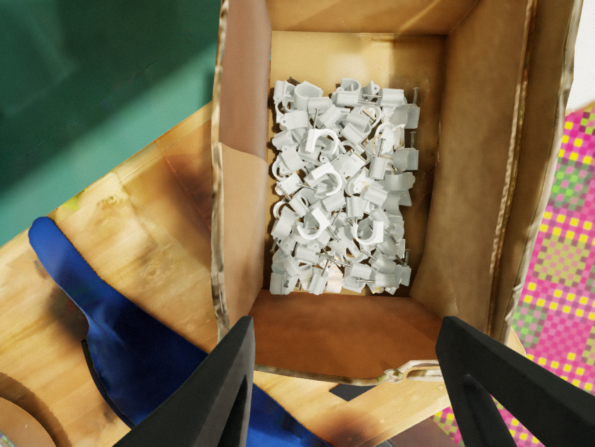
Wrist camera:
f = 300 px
In the real scene, the white plastic clip @ column 318, row 216 and the white clips @ column 347, row 121 are separated by 7.7 cm, point to point.
The camera's distance to the white clips @ column 347, row 121 comes out to 23.1 cm.
Of the blue cloth @ column 132, row 343 and the white plastic clip @ column 318, row 216, the one farther from the camera is the blue cloth.
Going straight from the blue cloth @ column 132, row 343 to the point at column 390, row 108 covers 29.8 cm.
Measured point to point, the point at column 320, row 45 and the point at column 265, row 312 are 21.4 cm apart.
